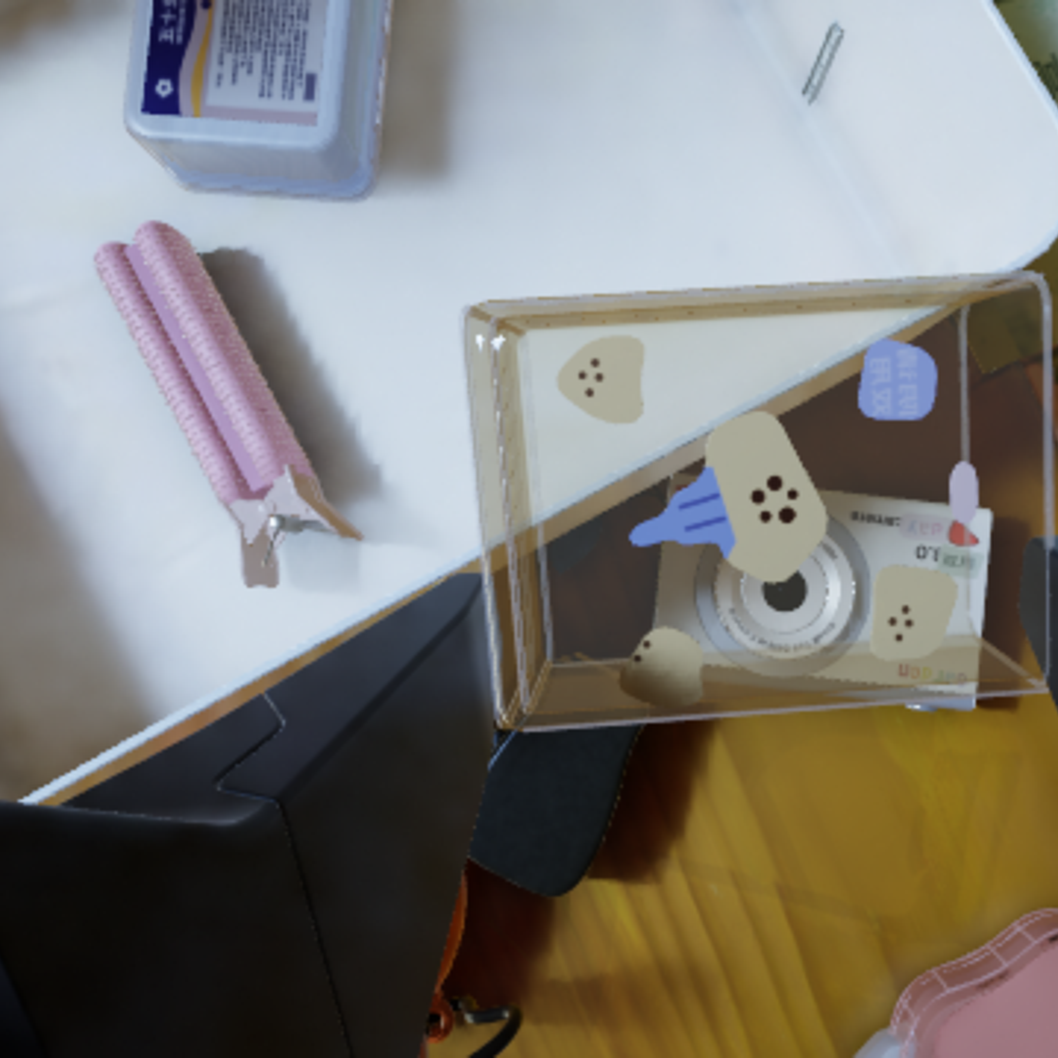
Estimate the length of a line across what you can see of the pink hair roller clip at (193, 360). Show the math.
Real size ~ 9.1 cm
Endpoints: (131, 247), (288, 531)
Apparent size = sqrt((288 - 131)**2 + (531 - 247)**2) = 325 px
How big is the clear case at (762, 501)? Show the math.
Real size ~ 6.1 cm
Endpoints: (476, 517), (1054, 485)
Apparent size = sqrt((1054 - 476)**2 + (517 - 485)**2) = 579 px
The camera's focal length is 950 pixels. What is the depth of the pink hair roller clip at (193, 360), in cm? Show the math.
Depth = focal length * real size / apparent size = 950 * 9.1 / 325 = 26.6 cm
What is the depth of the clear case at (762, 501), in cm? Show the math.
Depth = focal length * real size / apparent size = 950 * 6.1 / 579 = 10.0 cm
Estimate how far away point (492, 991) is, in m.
0.274
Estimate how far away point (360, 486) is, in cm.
28.2
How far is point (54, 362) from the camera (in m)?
0.283
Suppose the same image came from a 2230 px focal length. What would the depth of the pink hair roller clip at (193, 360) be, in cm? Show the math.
Depth = focal length * real size / apparent size = 2230 * 9.1 / 325 = 62.4 cm
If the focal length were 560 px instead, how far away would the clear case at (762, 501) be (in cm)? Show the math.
Depth = focal length * real size / apparent size = 560 * 6.1 / 579 = 5.9 cm
